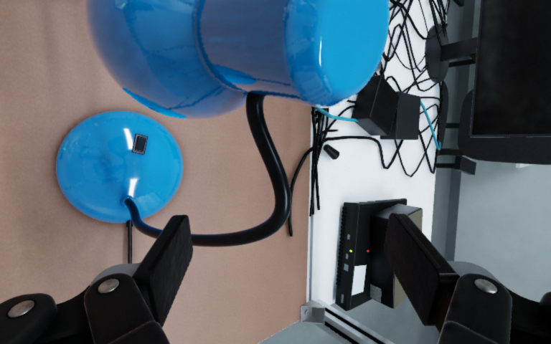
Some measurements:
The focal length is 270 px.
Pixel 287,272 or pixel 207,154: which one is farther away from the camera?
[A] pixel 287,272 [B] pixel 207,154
[A]

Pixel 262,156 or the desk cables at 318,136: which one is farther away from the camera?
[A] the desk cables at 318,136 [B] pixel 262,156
[A]

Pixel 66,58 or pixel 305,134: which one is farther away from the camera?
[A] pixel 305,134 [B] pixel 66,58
[A]

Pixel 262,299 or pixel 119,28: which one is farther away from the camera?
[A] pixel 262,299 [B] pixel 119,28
[A]

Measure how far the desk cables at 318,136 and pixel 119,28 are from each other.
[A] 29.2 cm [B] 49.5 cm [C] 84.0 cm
[B]

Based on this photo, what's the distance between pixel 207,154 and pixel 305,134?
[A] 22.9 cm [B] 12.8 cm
[A]

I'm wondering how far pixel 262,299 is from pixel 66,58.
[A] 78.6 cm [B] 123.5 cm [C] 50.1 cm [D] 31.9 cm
[C]

